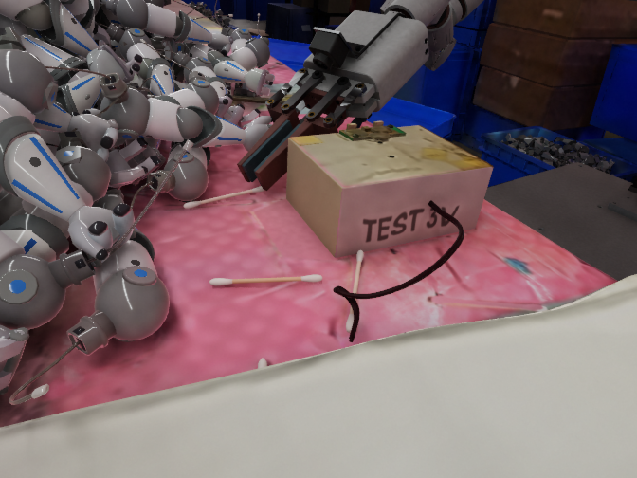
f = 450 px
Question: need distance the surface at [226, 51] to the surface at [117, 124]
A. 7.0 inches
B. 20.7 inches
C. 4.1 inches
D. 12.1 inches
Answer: D

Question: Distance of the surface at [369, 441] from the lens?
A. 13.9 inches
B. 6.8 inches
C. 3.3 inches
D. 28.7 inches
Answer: B

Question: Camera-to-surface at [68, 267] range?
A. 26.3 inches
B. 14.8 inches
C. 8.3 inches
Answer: C

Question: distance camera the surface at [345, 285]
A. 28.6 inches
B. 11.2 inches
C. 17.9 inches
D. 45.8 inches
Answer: B

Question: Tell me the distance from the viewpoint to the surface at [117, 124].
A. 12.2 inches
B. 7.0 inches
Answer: A

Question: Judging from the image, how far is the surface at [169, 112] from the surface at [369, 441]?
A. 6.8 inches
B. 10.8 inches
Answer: B

